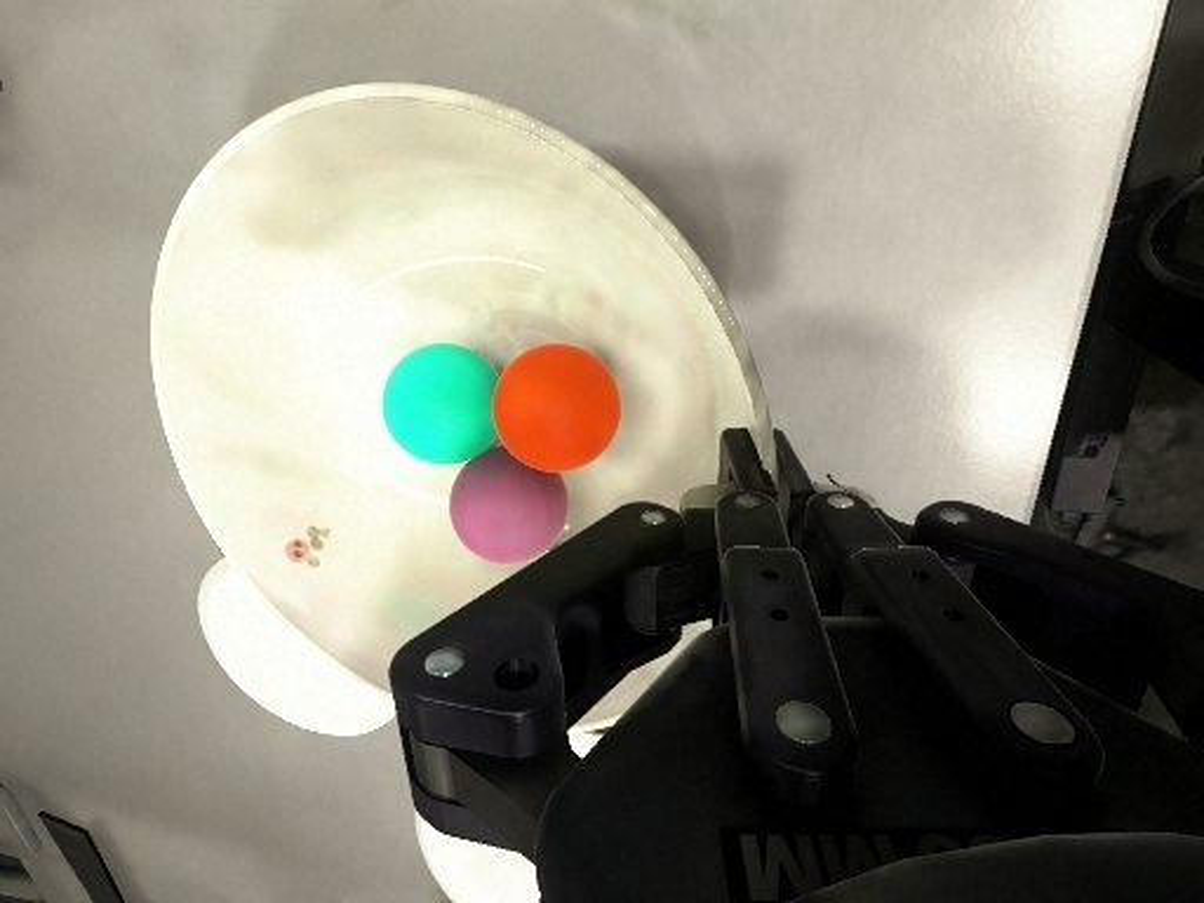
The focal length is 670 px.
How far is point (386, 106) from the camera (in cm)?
14.5
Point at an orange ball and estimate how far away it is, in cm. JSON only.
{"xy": [544, 429], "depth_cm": 19.0}
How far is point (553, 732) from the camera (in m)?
0.086
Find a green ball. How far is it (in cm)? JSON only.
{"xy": [431, 377], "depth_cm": 20.2}
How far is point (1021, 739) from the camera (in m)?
0.071
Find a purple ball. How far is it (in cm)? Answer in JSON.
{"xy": [497, 511], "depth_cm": 20.6}
